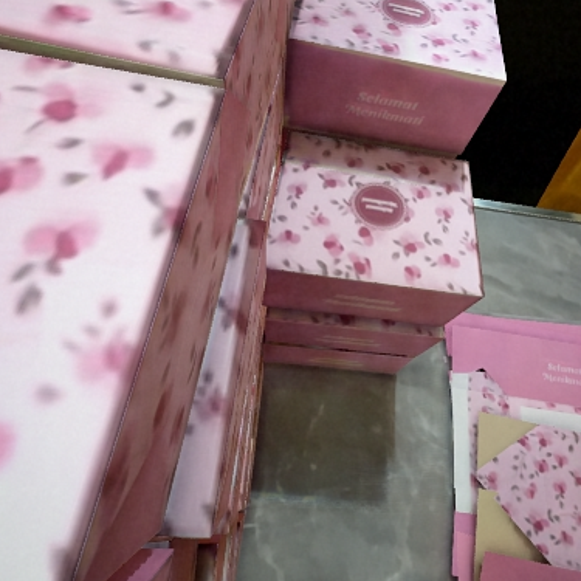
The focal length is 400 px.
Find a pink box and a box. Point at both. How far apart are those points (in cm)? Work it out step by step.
Pink box: pixel (371, 336), depth ≈ 32.6 cm
Box: pixel (247, 205), depth ≈ 17.9 cm
Offset across the image ≈ 11.6 cm
Depth offset = 32.6 - 17.9 = 14.7 cm
Distance = √(offset across the image² + depth offset²) = √(11.6² + 14.7²) = 18.7 cm
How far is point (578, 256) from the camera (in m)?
0.55
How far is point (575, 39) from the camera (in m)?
0.60
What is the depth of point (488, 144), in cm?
71.6
